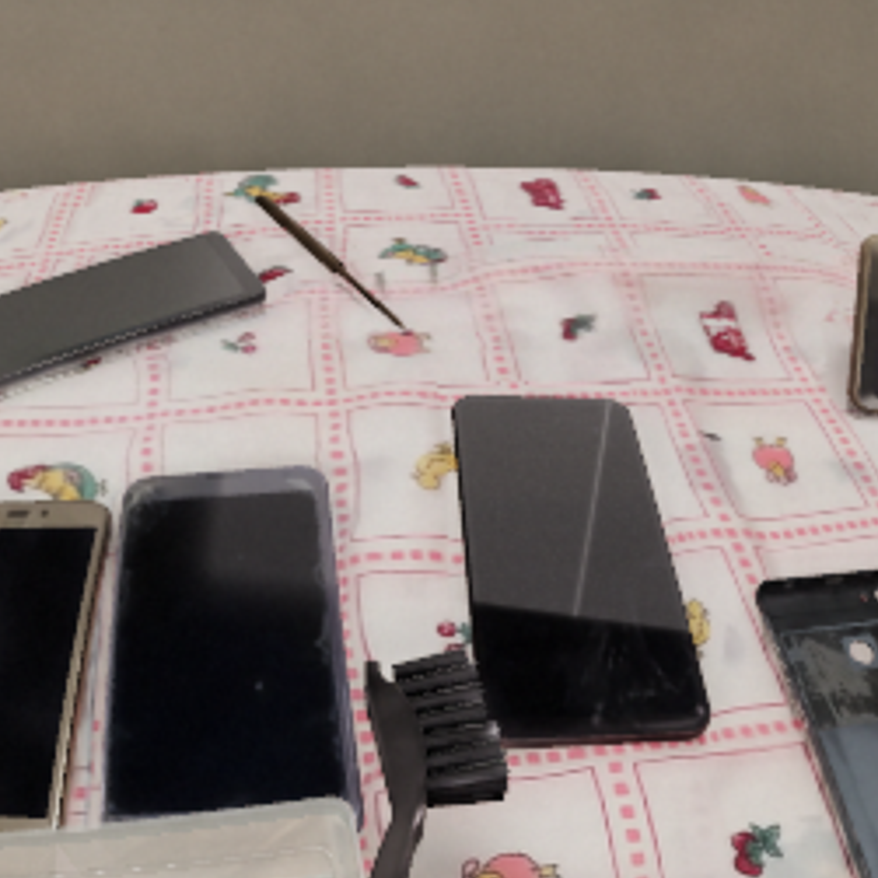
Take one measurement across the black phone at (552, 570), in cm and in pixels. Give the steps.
True size ≈ 7.7 cm
Edges: (466, 578), (671, 560)
Size in the image = sqrt((671 - 466)^2 + (578 - 560)^2) = 206 px
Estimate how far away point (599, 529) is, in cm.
34.5
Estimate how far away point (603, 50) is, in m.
0.505
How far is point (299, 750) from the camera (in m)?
0.278
